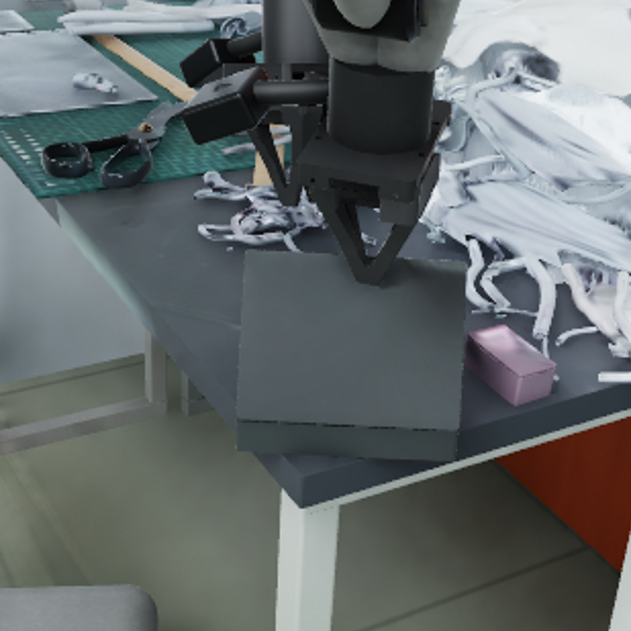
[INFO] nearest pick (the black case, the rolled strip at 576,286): the black case
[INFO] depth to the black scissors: 113 centimeters
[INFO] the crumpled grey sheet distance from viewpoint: 98 centimeters
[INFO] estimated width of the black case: 14 centimeters
